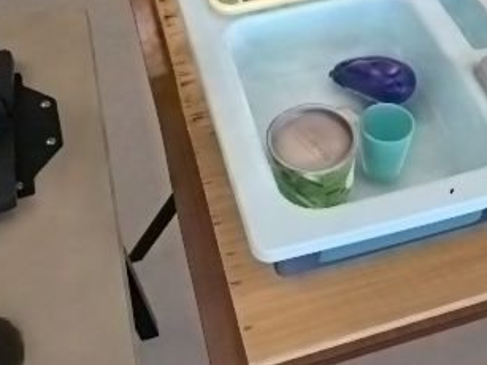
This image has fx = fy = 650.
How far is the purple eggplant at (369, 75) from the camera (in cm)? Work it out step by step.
Actual size ≈ 7.2 cm
Opposite edges: (336, 64), (415, 90)
Size in the image = √((415 - 336)² + (90 - 64)²) = 83 px
Depth = focal length × actual size / size in the image = 650 × 7.2 / 83 = 56.4 cm
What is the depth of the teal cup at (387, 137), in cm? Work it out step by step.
Actual size ≈ 6.0 cm
Opposite edges: (387, 103), (387, 180)
Size in the image = 180 - 103 = 77 px
Depth = focal length × actual size / size in the image = 650 × 6.0 / 77 = 50.6 cm
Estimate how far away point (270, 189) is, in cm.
43.3
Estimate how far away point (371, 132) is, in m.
0.505
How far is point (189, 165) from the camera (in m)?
0.568
